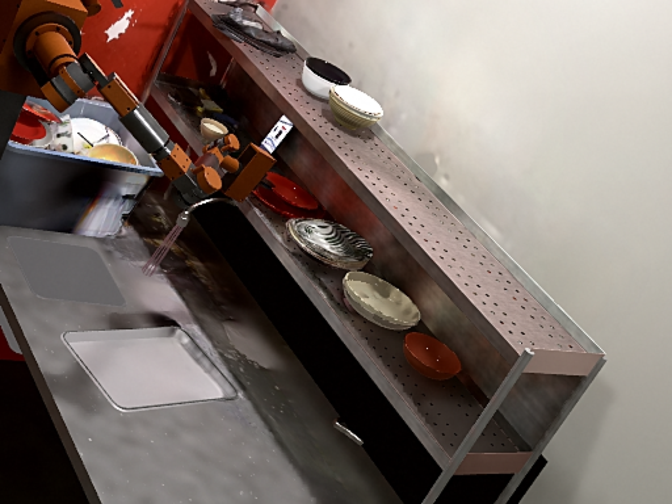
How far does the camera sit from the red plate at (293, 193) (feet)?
11.8 feet.
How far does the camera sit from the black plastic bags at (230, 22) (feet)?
12.2 feet.
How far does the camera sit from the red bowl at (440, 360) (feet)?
10.5 feet.
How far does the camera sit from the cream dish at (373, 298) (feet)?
10.9 feet.
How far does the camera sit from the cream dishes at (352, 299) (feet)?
10.5 feet.
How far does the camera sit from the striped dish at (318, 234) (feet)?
11.2 feet.
